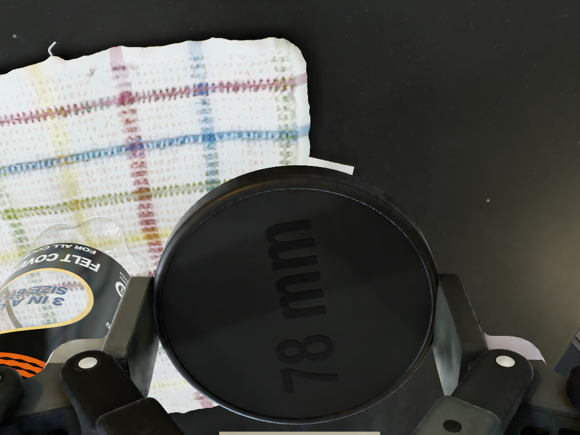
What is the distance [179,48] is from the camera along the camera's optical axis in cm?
37.8

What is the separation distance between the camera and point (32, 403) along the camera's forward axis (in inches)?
5.76

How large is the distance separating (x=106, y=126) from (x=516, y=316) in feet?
0.938

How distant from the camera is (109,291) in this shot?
0.358m

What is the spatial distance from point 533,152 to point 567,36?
67 millimetres

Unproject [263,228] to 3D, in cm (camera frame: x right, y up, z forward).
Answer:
(-0.7, -0.3, 18.0)

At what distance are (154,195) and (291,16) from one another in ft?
0.434

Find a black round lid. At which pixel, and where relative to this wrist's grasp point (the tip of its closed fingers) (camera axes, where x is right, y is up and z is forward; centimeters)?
[348, 302], offset (1.4, -0.3, -1.5)

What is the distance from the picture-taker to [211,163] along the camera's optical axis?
409 millimetres

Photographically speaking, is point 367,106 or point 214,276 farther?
point 367,106

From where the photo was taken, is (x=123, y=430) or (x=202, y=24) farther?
(x=202, y=24)

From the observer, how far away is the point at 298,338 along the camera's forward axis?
0.195 meters

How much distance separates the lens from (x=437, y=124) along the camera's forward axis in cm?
40.3

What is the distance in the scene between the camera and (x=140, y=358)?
0.171 m

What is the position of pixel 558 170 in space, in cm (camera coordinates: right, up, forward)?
(15.9, 2.8, 41.5)

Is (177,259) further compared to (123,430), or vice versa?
(177,259)

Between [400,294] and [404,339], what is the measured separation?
0.58 inches

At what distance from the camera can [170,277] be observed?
0.186 meters
